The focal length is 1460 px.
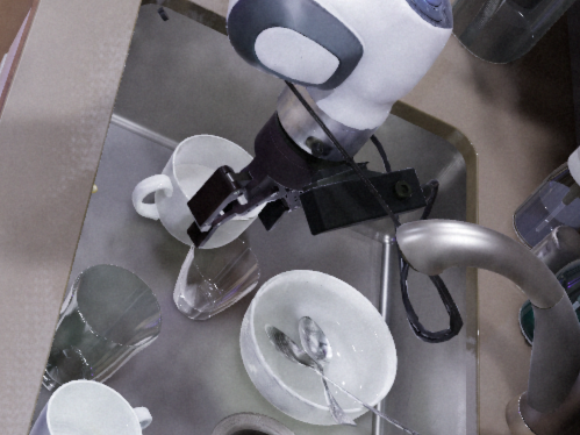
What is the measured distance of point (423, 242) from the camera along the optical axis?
1.166 meters

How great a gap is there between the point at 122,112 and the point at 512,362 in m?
0.511

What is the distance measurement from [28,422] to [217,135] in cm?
59.2

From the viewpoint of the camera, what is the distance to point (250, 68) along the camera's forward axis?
60.61 inches

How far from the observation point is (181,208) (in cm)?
147.6

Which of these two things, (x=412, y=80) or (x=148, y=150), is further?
(x=148, y=150)

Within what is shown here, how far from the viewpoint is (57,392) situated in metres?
1.250

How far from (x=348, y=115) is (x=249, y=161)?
0.321 meters

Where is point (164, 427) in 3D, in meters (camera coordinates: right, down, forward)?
(-0.119, 0.199, 1.382)

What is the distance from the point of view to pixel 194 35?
151.6cm

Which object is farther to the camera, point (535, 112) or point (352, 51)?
point (535, 112)

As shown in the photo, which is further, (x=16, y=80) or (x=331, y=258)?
(x=331, y=258)

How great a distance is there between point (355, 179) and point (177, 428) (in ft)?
1.012

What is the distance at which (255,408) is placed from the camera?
1455mm

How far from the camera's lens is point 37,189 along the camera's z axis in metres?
1.222

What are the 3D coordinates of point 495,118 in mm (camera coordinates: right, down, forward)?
(227, -110, 1614)

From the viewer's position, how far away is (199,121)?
1.593m

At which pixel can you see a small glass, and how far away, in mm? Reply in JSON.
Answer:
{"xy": [231, 275], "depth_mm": 1487}

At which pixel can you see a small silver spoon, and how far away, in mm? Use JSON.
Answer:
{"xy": [330, 400], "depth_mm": 1417}

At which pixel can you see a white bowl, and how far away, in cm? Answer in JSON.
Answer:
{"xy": [346, 327], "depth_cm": 150.0}

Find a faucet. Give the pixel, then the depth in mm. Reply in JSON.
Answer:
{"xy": [555, 357], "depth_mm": 1241}
